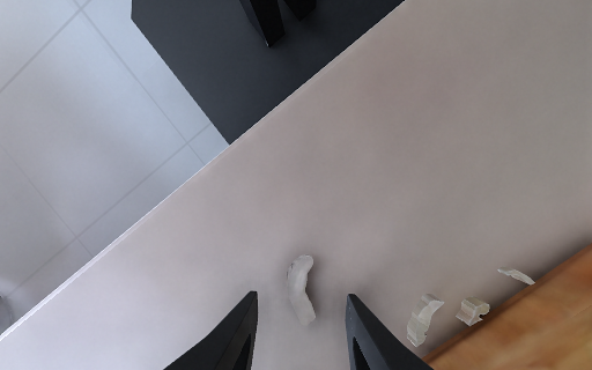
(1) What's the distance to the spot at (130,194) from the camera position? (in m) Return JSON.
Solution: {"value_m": 0.954}
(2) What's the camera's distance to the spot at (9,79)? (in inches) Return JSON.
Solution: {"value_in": 36.9}
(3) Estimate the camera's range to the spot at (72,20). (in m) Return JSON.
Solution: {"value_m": 0.896}
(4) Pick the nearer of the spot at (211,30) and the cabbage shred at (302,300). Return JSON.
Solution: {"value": "cabbage shred at (302,300)"}
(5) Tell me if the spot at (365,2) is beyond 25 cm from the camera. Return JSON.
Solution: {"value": true}
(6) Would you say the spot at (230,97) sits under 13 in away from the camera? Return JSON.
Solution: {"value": false}
